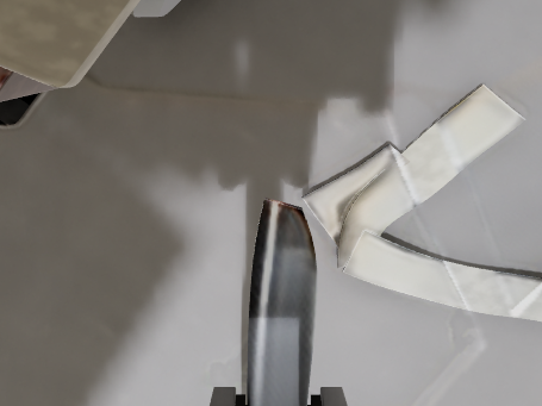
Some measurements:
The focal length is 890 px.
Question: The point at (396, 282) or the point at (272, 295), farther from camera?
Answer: point at (396, 282)

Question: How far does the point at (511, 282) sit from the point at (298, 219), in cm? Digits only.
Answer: 13.7

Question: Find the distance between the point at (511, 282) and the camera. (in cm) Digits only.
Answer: 28.1

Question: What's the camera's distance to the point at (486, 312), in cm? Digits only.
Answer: 28.4

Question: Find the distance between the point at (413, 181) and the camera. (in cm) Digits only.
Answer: 27.6

